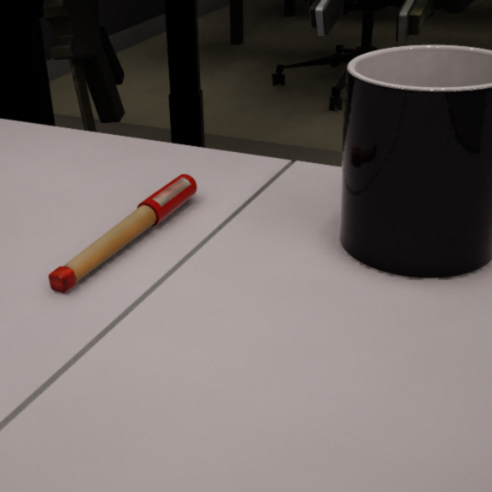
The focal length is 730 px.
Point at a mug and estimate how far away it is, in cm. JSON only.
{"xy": [464, 102], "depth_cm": 32.3}
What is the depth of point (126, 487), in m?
0.260
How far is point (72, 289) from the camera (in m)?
0.382
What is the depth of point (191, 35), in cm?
176.4
